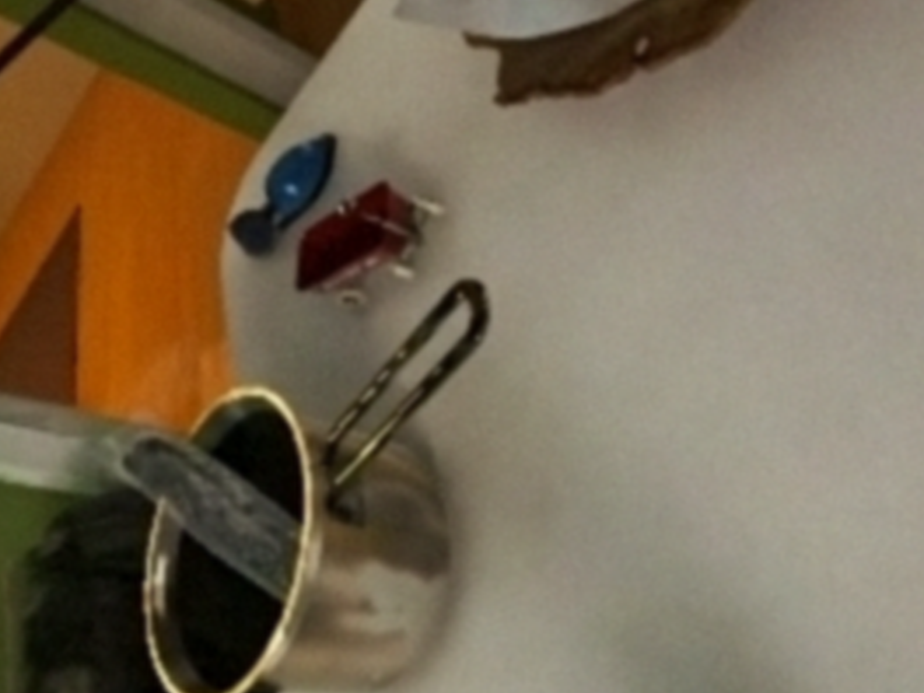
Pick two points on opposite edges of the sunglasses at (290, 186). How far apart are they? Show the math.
Physical size ≈ 12.1 cm
Endpoints: (241, 247), (332, 136)
Size in pixels = √((332 - 241)² + (247 - 136)²) = 144 px
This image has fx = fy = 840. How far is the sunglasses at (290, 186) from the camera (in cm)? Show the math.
Depth = focal length · physical size / size in pixels = 840 · 12.1 / 144 = 70.6 cm
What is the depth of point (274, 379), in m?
0.663
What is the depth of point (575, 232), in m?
0.447
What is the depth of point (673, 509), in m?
0.360
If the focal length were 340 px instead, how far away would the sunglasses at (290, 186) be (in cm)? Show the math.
Depth = focal length · physical size / size in pixels = 340 · 12.1 / 144 = 28.6 cm
